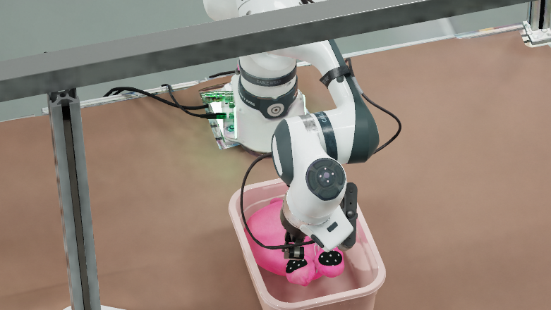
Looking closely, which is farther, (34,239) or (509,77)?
(509,77)

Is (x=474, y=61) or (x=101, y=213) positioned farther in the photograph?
(x=474, y=61)

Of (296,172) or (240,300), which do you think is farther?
(240,300)

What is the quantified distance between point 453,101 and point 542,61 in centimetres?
22.8

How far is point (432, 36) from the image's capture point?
5995mm

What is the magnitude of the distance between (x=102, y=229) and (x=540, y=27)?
1.07m

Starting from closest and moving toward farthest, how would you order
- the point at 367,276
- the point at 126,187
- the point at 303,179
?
the point at 303,179 < the point at 367,276 < the point at 126,187

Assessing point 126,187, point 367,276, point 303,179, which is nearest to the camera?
point 303,179

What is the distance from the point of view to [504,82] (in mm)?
4761

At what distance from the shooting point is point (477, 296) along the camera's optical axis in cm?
433.0

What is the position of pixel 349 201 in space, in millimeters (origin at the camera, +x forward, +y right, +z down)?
(4011, 131, 83)

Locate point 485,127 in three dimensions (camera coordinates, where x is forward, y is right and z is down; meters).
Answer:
(4.664, 0.431, -0.056)

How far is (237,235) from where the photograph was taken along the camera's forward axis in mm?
4268

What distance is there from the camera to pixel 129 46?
3107 mm

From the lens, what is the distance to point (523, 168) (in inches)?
180.24

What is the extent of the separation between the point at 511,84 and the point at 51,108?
1.86 m

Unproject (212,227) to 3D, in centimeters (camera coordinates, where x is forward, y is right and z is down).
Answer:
(447.6, -12.5, 14.2)

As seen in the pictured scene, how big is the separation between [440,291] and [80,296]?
1.16 metres

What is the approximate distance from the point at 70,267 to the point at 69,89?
325mm

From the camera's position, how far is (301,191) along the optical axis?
150.91 inches

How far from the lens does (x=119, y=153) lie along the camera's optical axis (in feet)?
15.19

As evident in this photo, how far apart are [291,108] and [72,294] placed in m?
1.29

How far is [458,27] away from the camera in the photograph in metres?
6.02
